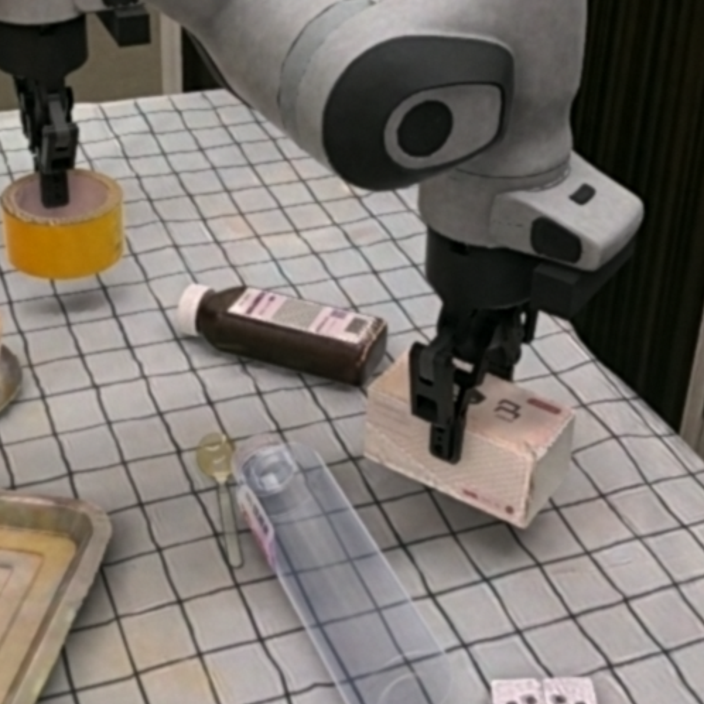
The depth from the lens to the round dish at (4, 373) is 107cm.
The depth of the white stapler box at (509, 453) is 86cm.
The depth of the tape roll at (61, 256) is 110cm.
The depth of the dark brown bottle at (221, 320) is 108cm.
